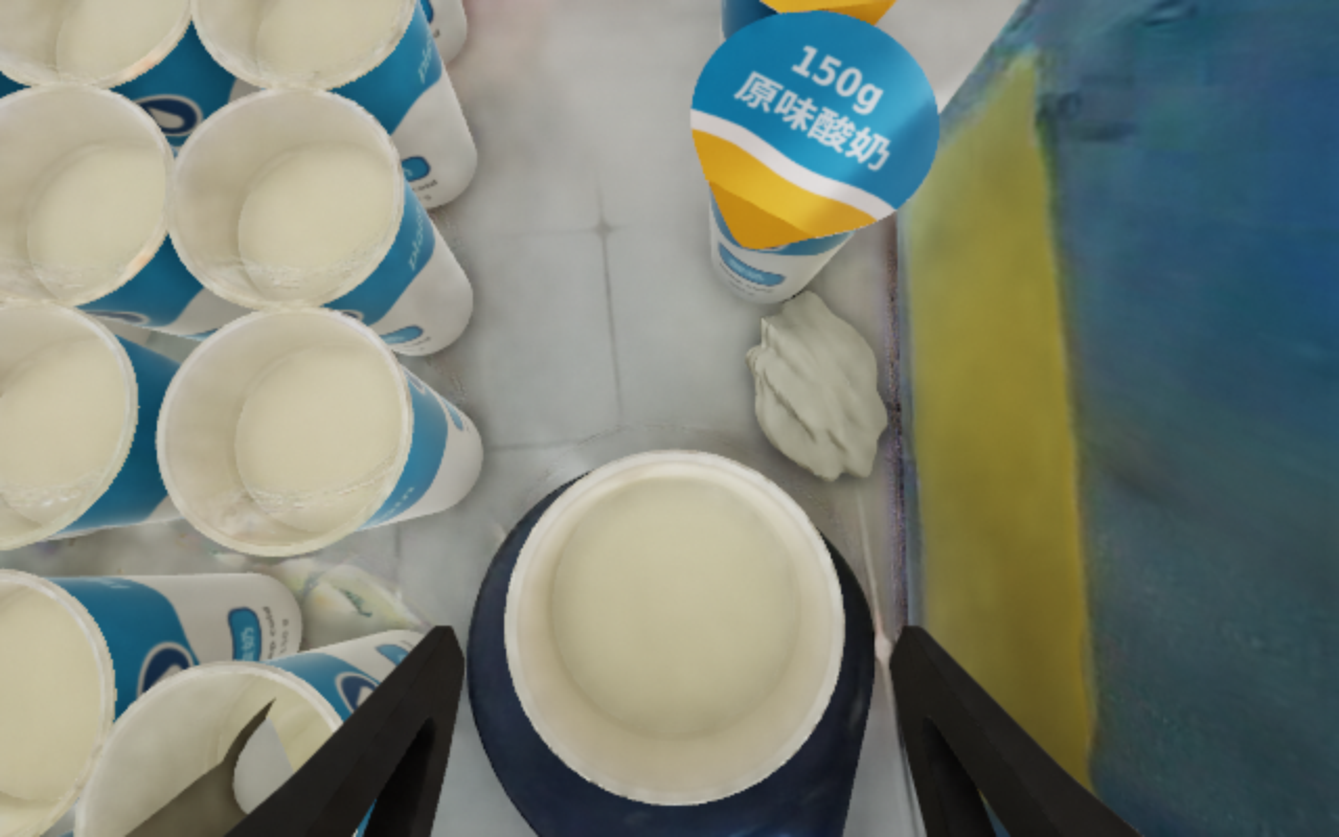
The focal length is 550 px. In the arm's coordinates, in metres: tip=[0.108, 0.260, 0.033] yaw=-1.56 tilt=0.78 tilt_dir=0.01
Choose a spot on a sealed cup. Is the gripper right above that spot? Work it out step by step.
Sealed cup: pixel (854, 139)
Spot straight below the gripper: (675, 617)
Gap right in the image ≈ 0.054 m
Gap up in the image ≈ 0.136 m
Image right, in the arm's axes = (cos(yaw), sin(yaw)) = (cos(-1.56), sin(-1.56)) = (0.011, -1.000)
Image up, in the arm's axes = (-sin(yaw), cos(yaw)) = (1.000, 0.011)
Move = gap right × image right + gap up × image up = 0.054 × (0.011, -1.000) + 0.136 × (1.000, 0.011) = (0.137, -0.053) m
Target = tip + move = (0.108, 0.260) + (0.137, -0.053) = (0.245, 0.207) m
Length of the move = √(0.137² + (-0.053)²) = 0.147 m
Lined up (within 0.02 m)? 0.147 ≥ 0.02, so no
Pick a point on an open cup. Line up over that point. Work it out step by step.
Open cup: pixel (245, 218)
Spot straight below the gripper: (675, 617)
Gap right in the image ≈ -0.145 m
Gap up in the image ≈ 0.123 m
Image right, in the arm's axes = (cos(yaw), sin(yaw)) = (cos(-1.56), sin(-1.56)) = (0.011, -1.000)
Image up, in the arm's axes = (-sin(yaw), cos(yaw)) = (1.000, 0.011)
Move = gap right × image right + gap up × image up = -0.145 × (0.011, -1.000) + 0.123 × (1.000, 0.011) = (0.121, 0.146) m
Target = tip + move = (0.108, 0.260) + (0.121, 0.146) = (0.229, 0.406) m
Length of the move = √(0.121² + 0.146²) = 0.190 m
Lined up before moving (within 0.02 m)? 0.190 ≥ 0.02, so no
